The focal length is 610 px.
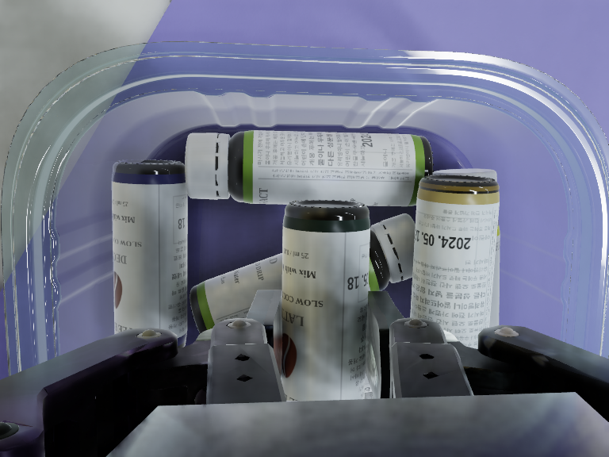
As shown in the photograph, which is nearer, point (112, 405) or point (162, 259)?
point (112, 405)

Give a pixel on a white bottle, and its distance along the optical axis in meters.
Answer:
(339, 331), 0.158 meters

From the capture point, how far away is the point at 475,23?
8.20 inches

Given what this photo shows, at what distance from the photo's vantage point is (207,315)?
19.3 cm

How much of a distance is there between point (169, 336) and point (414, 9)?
14.1 cm

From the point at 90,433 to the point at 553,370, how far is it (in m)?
0.087

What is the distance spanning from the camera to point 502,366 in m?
0.127

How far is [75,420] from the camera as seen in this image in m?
0.107

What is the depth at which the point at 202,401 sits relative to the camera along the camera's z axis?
0.132 metres

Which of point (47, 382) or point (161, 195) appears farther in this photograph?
point (161, 195)

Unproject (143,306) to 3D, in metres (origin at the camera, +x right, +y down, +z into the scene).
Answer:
(-0.051, 0.025, 0.190)

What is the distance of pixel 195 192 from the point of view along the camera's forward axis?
19.0 centimetres

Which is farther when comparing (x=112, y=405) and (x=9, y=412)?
(x=112, y=405)

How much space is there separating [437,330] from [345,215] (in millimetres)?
39

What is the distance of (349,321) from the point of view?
15.8 cm

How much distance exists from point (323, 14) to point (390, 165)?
5.9cm

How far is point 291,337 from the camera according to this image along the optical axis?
0.162 m

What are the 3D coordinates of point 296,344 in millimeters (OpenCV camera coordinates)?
(-2, 31, 160)
